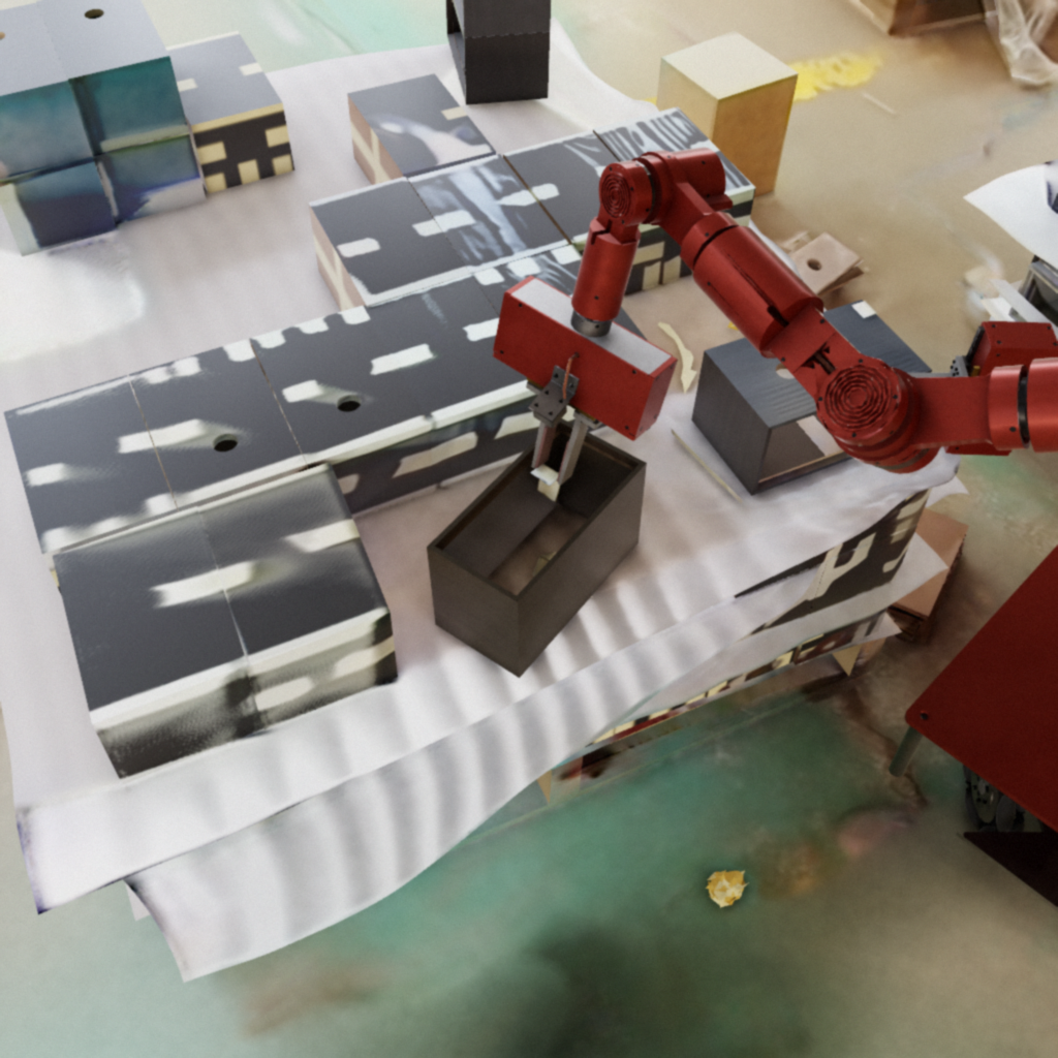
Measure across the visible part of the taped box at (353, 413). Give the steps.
Actual size: about 23.8 cm
Opposite edges: (310, 320), (395, 503)
Size in the image = sqrt((395 - 310)^2 + (503 - 320)^2) = 202 px
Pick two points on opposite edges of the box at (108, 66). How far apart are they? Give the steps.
Actual size: about 13.2 cm
Opposite edges: (68, 82), (165, 46)
Size in the image = sqrt((165 - 68)^2 + (82 - 46)^2) = 103 px
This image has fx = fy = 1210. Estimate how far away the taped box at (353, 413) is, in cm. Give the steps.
Depth = focal length * actual size / size in the image = 1210 * 23.8 / 202 = 142.6 cm
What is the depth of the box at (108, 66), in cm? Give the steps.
Depth = focal length * actual size / size in the image = 1210 * 13.2 / 103 = 155.1 cm
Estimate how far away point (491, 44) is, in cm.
181.2
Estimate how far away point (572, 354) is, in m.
1.08
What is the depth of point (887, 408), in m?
0.85
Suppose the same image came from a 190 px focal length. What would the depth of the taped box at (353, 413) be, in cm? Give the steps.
Depth = focal length * actual size / size in the image = 190 * 23.8 / 202 = 22.4 cm
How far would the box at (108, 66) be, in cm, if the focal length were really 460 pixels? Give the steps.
Depth = focal length * actual size / size in the image = 460 * 13.2 / 103 = 59.0 cm
